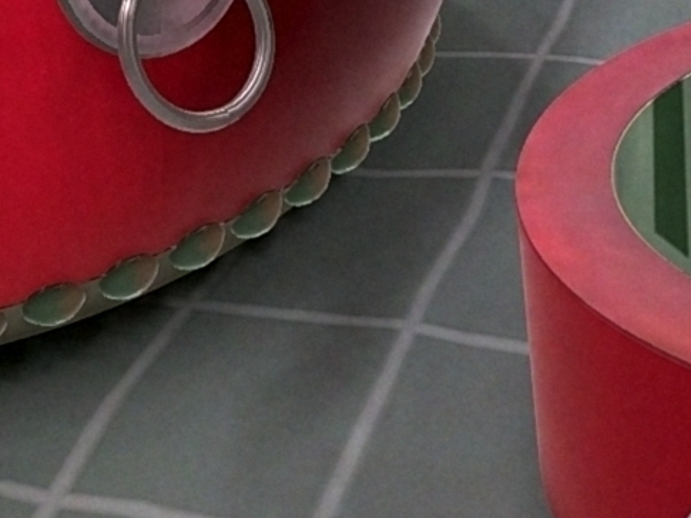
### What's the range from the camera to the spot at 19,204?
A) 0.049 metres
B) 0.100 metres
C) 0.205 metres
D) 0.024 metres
C)

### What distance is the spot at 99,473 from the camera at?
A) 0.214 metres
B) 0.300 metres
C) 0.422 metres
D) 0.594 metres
A)

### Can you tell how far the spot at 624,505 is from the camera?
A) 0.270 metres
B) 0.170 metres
B)

